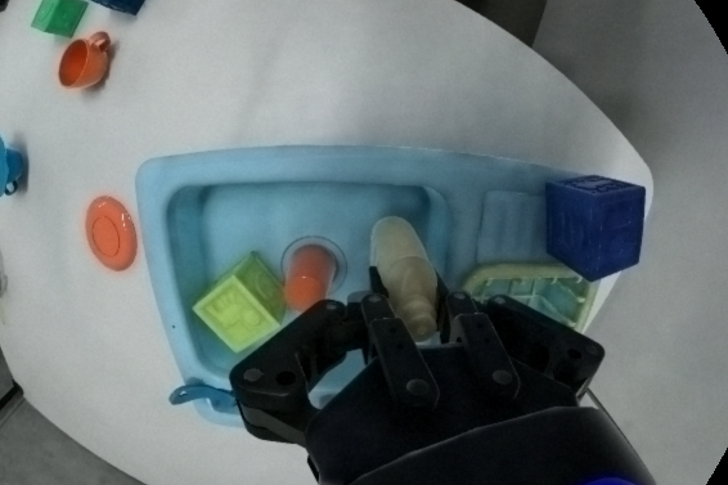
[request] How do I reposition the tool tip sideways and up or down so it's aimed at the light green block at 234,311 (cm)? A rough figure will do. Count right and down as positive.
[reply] -12, +4
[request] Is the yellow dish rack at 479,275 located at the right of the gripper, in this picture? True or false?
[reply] true
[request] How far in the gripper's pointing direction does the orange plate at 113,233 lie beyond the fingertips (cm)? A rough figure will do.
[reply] 11
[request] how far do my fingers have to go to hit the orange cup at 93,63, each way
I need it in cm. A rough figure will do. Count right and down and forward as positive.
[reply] -30, -20, +9
